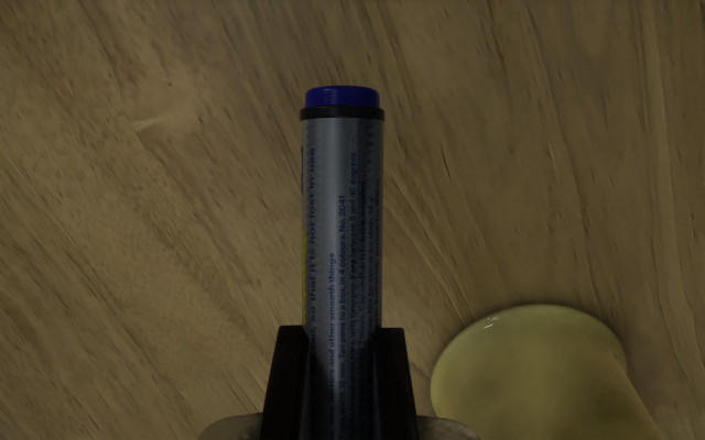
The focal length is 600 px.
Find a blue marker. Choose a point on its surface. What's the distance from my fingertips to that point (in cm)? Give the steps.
Where the fingertips would meet: at (343, 360), depth ≈ 14.0 cm
Blue marker: at (326, 167), depth ≈ 12.5 cm
Ahead = object depth - fingertip depth = 12.5 - 14.0 = -1.5 cm
Right of the fingertips ≈ -0.3 cm
Down from the fingertips ≈ -4.4 cm
Total distance = sqrt(ahead^2 + right^2 + down^2) = sqrt((-1.5)^2 + (-0.3)^2 + (-4.4)^2) = 4.7 cm
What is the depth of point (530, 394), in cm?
23.8
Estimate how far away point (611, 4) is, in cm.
21.7
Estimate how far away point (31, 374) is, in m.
0.298
